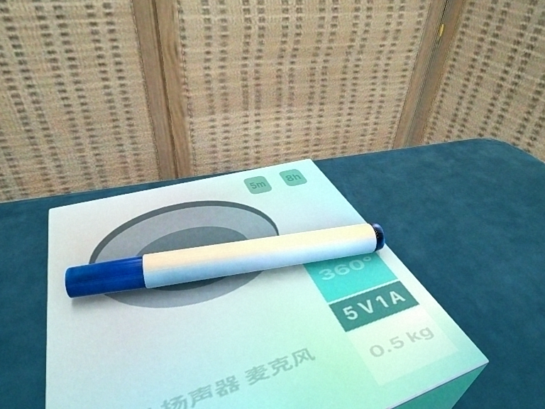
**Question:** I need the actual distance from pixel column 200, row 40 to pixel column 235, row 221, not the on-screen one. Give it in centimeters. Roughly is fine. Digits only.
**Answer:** 49

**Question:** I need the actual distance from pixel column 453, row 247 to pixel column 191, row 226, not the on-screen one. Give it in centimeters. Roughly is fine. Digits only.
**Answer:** 26

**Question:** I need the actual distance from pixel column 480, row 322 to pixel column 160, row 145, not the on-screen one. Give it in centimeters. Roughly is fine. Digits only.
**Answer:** 57

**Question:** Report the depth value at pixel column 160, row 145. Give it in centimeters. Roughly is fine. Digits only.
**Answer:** 69

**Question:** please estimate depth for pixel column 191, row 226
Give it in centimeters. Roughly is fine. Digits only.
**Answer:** 21

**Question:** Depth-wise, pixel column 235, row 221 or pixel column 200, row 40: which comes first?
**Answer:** pixel column 235, row 221

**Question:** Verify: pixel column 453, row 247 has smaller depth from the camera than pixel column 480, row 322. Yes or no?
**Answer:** No.

